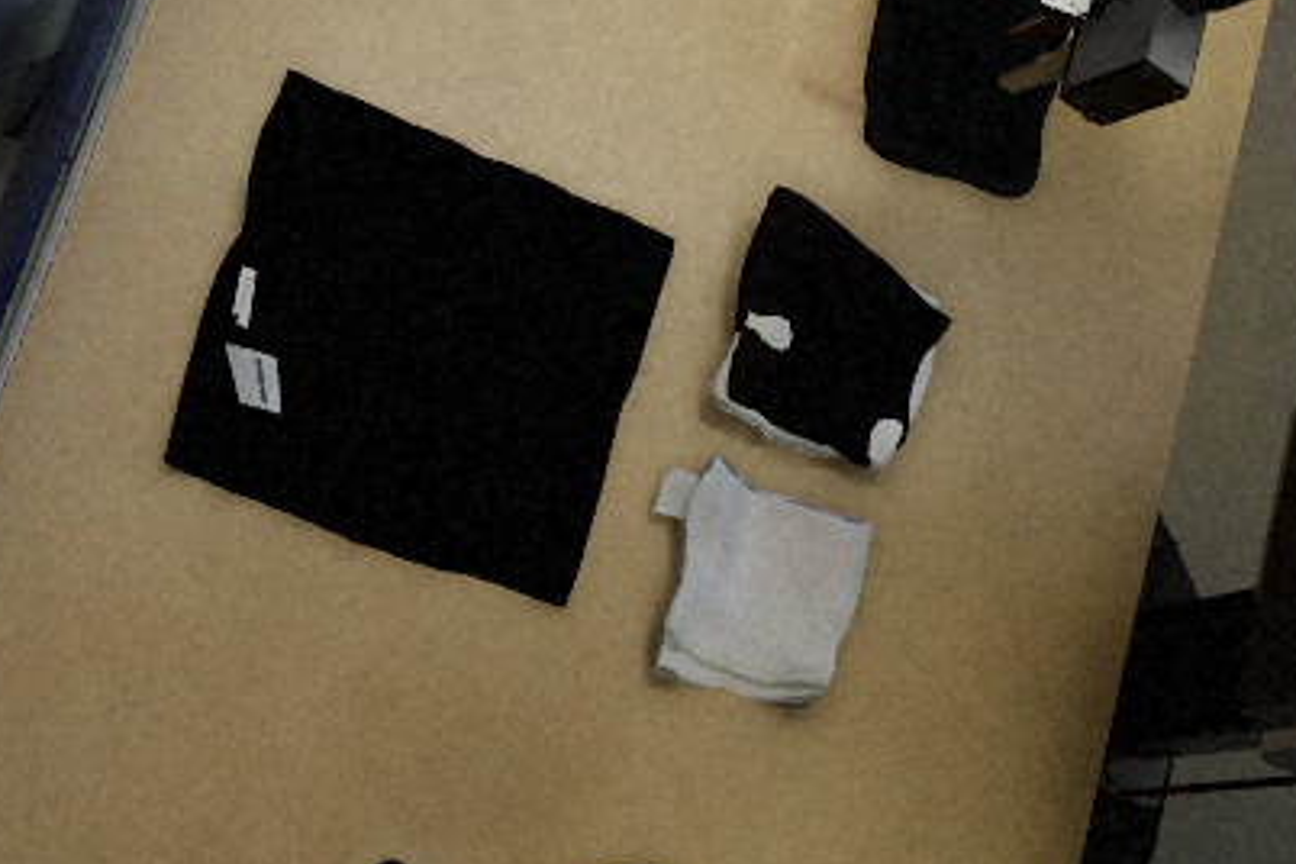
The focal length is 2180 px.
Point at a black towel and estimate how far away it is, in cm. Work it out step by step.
Position in the image: (456, 314)
Opposite edges: (216, 272), (621, 402)
Apparent span = √((621 − 216)² + (402 − 272)²) = 425 px
Actual span ≈ 30.8 cm
Depth = focal length × actual span / apparent span = 2180 × 30.8 / 425 = 158.0 cm
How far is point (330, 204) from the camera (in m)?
1.552
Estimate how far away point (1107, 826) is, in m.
2.263
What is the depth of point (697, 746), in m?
1.622
